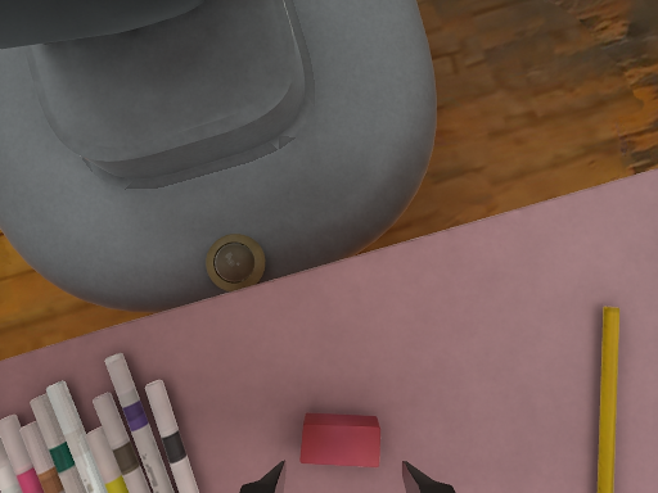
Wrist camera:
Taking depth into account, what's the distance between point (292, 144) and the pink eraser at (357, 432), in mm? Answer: 324mm
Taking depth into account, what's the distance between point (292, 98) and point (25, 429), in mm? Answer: 328mm
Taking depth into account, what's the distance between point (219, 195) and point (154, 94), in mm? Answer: 117mm
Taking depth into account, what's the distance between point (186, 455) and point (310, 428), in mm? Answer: 69mm
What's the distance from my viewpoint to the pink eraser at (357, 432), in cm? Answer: 21.7cm
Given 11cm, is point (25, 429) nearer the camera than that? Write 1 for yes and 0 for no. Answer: 0
